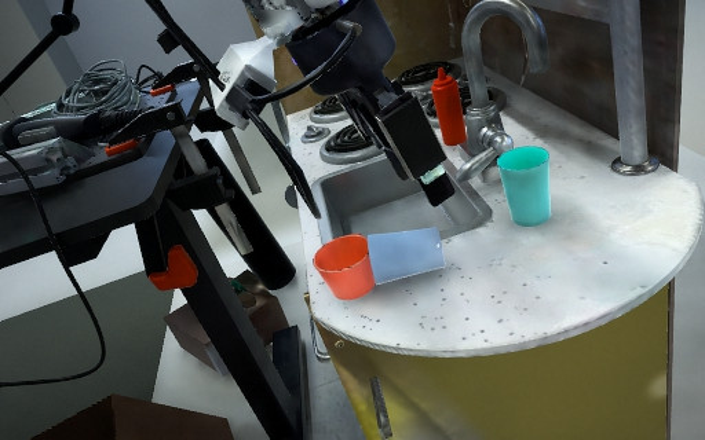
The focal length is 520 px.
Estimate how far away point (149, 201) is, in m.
0.486
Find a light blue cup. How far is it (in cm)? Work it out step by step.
Position in the image: (405, 245)
Edges: (370, 260), (441, 246)
Span in the image = √((441 − 370)² + (260 − 246)²) = 72 px
Real span ≈ 6.6 cm
Depth = focal length × real span ÷ span in the image = 520 × 6.6 ÷ 72 = 47.7 cm
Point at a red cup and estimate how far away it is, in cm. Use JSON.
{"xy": [343, 274], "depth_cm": 47.0}
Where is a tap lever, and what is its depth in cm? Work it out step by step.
Position in the image: (500, 140)
Edges: (457, 172), (506, 134)
Span in the image = √((506 − 457)² + (172 − 134)²) = 62 px
Real span ≈ 6.7 cm
Depth = focal length × real span ÷ span in the image = 520 × 6.7 ÷ 62 = 56.2 cm
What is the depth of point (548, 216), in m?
0.508
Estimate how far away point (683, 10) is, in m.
0.441
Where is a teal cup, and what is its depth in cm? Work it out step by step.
Position in the image: (521, 184)
Edges: (522, 147), (525, 226)
Span in the image = √((525 − 522)² + (226 − 147)²) = 79 px
Real span ≈ 7.8 cm
Depth = focal length × real span ÷ span in the image = 520 × 7.8 ÷ 79 = 51.3 cm
